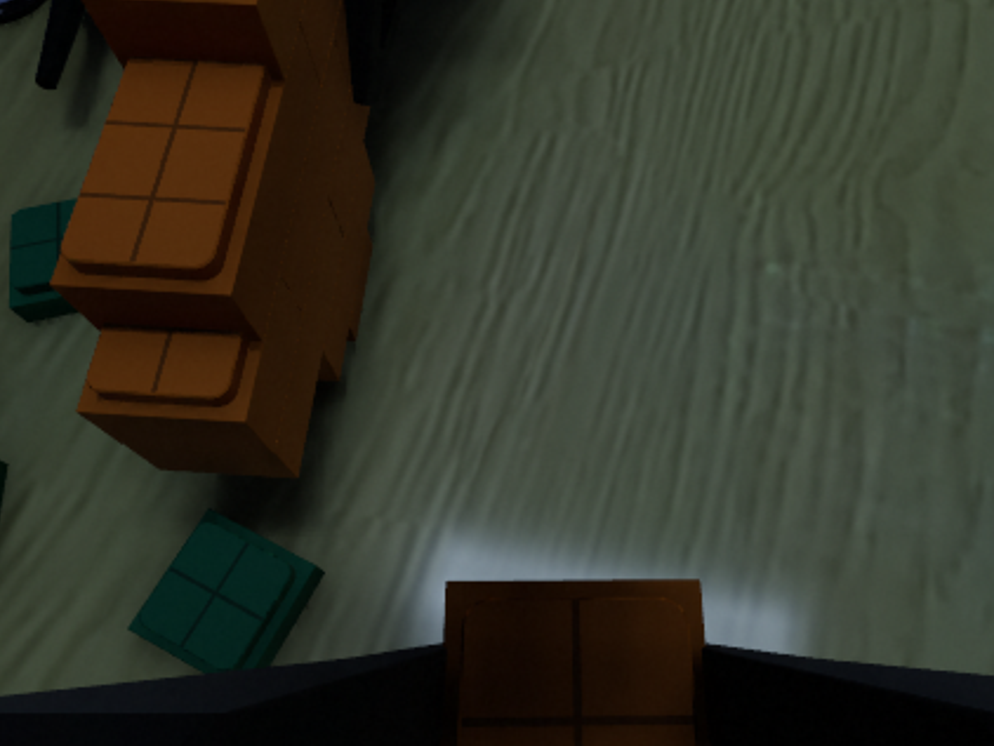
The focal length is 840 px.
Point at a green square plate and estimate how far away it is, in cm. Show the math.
Pixel: (248, 608)
Endpoints: (169, 566), (287, 636)
Apparent size = √((287 − 169)² + (636 − 566)²) = 137 px
True size ≈ 3.2 cm
Distance = focal length × true size ÷ apparent size = 840 × 3.2 ÷ 137 = 19.6 cm
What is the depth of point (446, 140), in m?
0.269
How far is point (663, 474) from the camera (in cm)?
22.2
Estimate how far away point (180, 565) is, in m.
0.197
